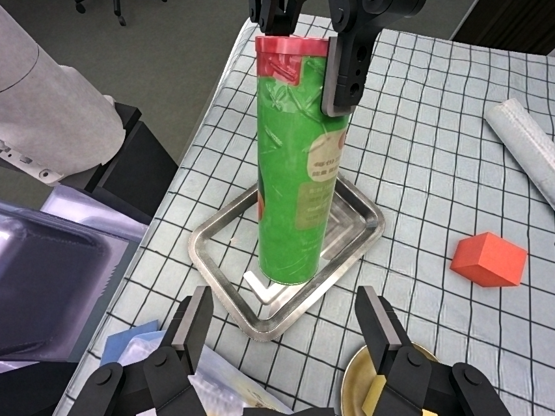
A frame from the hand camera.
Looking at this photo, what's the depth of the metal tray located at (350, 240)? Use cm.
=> 34.3 centimeters from the camera.
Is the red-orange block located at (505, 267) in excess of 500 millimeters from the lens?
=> no
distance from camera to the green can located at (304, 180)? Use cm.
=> Maybe 16.5 centimeters.
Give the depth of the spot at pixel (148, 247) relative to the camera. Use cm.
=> Around 34.1 centimeters.
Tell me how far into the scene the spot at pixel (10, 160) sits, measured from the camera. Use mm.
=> 379 millimeters from the camera.
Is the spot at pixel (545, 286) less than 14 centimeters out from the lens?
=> no
